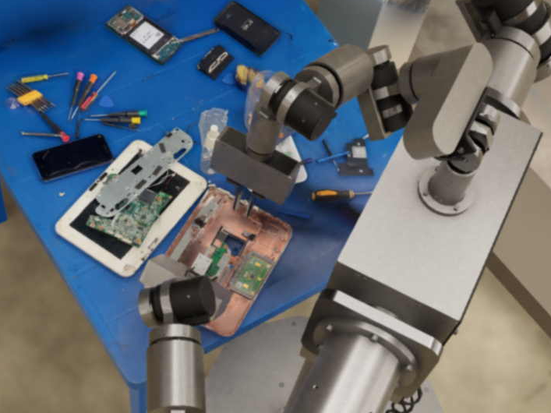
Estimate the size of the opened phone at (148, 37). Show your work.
Physical span ≈ 16.4 cm
Endpoints: (115, 14), (173, 55)
Apparent span = √((173 - 115)² + (55 - 14)²) = 71 px
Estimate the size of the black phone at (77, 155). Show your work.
Physical span ≈ 15.2 cm
Endpoints: (36, 168), (109, 146)
Apparent span = √((109 - 36)² + (168 - 146)²) = 76 px
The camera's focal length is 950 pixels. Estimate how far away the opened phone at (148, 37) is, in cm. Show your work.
Distance from the camera = focal length · physical span / apparent span = 950 · 16.4 / 71 = 219.4 cm
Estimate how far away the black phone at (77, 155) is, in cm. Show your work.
Distance from the camera = focal length · physical span / apparent span = 950 · 15.2 / 76 = 190.0 cm
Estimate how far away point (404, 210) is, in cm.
116.7
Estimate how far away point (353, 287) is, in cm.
115.5
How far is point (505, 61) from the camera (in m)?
1.36
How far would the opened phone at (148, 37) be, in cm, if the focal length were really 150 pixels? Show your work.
Distance from the camera = focal length · physical span / apparent span = 150 · 16.4 / 71 = 34.6 cm
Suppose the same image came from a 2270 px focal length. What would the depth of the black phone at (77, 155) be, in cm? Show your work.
Distance from the camera = focal length · physical span / apparent span = 2270 · 15.2 / 76 = 454.0 cm
